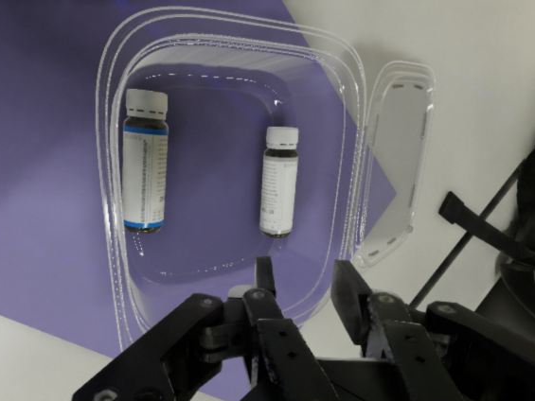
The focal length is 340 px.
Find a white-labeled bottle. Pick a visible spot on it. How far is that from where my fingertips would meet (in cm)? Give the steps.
Where the fingertips would meet: pixel (299, 275), depth ≈ 17.1 cm
White-labeled bottle: pixel (286, 173), depth ≈ 23.6 cm
Forward = object depth - fingertip depth = 23.6 - 17.1 = 6.5 cm
Right of the fingertips ≈ 0.3 cm
Down from the fingertips ≈ -6.1 cm
Total distance = √(forward² + right² + down²) = √(6.5² + 0.3² + (-6.1)²) = 8.9 cm
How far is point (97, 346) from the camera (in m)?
0.234
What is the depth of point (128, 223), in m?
0.197
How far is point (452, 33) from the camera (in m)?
0.319
